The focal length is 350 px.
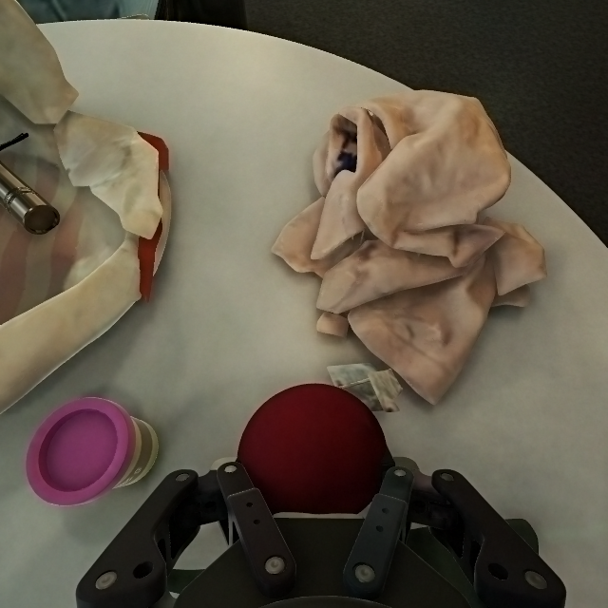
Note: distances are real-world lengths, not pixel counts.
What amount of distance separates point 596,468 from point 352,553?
20.1 cm

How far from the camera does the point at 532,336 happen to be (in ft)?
0.834

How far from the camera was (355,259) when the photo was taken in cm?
25.4

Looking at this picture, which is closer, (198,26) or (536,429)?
(536,429)

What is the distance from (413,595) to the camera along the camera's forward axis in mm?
99

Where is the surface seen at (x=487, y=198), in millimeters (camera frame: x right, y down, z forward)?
(121, -69, 231)

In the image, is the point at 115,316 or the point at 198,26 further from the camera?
the point at 198,26

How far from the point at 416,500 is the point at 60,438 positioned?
0.177m

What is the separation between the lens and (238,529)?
0.119 m

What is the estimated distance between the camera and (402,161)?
229 mm

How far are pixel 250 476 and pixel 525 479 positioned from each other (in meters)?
0.174

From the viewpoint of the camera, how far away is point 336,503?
0.150 metres

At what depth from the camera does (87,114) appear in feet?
1.162

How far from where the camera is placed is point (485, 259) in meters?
0.248

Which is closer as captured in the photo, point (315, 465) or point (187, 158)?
point (315, 465)

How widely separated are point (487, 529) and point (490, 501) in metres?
0.112

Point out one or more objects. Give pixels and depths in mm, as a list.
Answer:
- peach shirt [405, 191]: 233 mm

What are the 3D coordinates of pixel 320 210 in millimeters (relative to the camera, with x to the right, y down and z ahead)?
(13, -74, 280)
